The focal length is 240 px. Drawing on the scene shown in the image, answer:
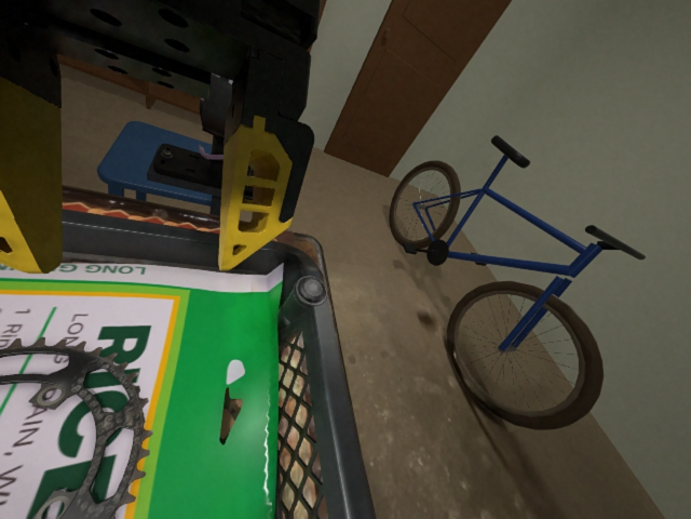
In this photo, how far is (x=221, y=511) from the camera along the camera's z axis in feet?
0.574

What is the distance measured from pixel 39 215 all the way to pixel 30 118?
31 mm

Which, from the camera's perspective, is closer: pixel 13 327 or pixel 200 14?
pixel 200 14

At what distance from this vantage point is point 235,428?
20.2 centimetres

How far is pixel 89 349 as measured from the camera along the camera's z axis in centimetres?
19.7

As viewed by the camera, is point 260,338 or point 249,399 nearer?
point 249,399

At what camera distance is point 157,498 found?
0.167m

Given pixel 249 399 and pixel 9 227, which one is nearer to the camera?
pixel 9 227

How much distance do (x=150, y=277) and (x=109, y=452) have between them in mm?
140

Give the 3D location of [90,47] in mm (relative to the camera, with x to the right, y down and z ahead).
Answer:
(-89, -74, 84)

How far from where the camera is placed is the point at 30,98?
0.077 metres

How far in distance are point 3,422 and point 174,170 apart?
0.315 metres

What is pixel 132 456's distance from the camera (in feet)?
0.562

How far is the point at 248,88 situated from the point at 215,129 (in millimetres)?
310

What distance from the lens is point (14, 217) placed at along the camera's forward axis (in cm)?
6.8

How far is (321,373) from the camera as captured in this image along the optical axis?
0.601 feet

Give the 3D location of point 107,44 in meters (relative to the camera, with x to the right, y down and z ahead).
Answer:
(-0.083, -0.075, 0.084)
